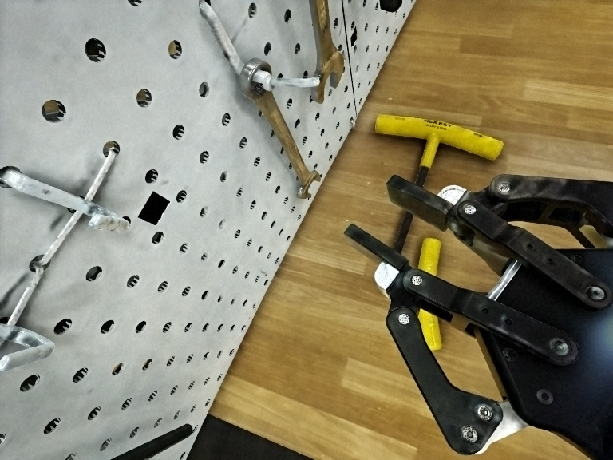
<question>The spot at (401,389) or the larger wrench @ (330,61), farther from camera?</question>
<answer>The spot at (401,389)</answer>
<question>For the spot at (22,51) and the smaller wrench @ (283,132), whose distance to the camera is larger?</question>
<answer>The smaller wrench @ (283,132)</answer>
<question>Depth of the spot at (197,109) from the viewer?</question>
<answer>167 millimetres</answer>
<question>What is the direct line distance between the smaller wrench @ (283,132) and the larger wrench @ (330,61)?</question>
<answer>56 millimetres</answer>
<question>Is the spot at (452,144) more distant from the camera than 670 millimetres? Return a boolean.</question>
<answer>False</answer>
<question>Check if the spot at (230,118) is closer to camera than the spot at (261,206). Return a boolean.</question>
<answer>True</answer>
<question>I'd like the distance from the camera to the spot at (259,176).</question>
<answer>248 millimetres</answer>
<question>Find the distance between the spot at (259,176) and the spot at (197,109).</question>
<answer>86 millimetres</answer>
